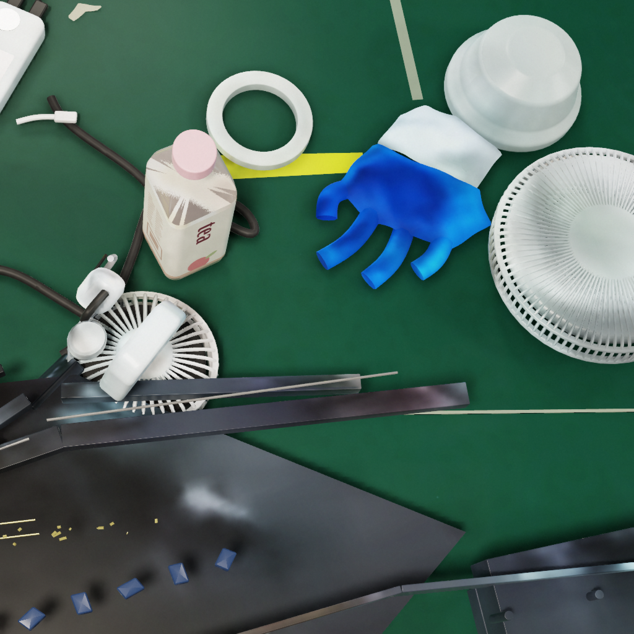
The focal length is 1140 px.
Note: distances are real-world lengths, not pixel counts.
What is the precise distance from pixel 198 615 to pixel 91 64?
1.873 ft

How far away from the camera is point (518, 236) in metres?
1.117

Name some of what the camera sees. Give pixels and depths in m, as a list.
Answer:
- white tape roll (270, 160): 1.155 m
- white fan (171, 353): 1.032 m
- blue glove (416, 208): 1.157 m

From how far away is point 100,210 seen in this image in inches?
44.11

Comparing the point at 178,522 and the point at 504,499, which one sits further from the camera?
the point at 504,499

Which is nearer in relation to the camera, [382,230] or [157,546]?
[157,546]

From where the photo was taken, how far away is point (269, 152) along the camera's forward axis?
115.8cm

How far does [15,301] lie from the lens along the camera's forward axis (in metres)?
1.075

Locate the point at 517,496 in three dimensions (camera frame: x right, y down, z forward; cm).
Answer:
(19.2, 17.2, 109.1)

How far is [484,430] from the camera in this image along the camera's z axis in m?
1.108

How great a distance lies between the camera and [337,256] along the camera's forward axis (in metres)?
1.130

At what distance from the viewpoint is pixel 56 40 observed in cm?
117.6

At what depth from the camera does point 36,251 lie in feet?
3.593

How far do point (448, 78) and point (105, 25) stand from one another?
367mm

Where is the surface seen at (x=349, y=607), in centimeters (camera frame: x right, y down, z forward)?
(2.6, 23.6, 92.2)

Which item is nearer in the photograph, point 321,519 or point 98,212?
point 321,519

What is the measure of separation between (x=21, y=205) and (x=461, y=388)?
18.23 inches

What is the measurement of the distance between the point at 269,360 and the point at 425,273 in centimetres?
18.2
